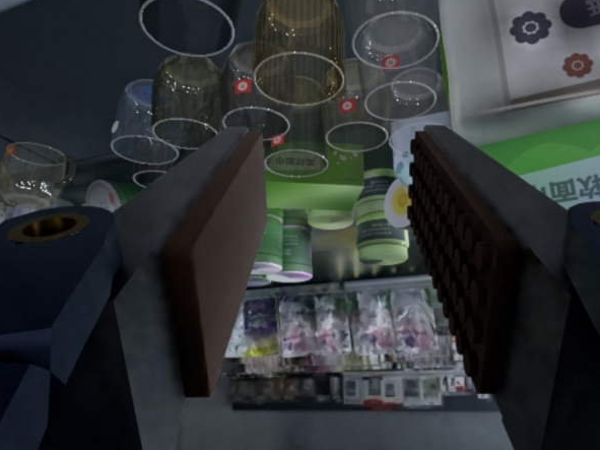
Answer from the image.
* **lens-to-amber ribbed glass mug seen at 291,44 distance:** 16.2 inches
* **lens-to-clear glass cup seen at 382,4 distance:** 14.5 inches
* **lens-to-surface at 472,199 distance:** 2.3 inches
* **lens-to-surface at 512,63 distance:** 10.7 inches
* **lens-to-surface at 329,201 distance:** 34.8 inches
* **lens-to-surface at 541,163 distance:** 11.0 inches
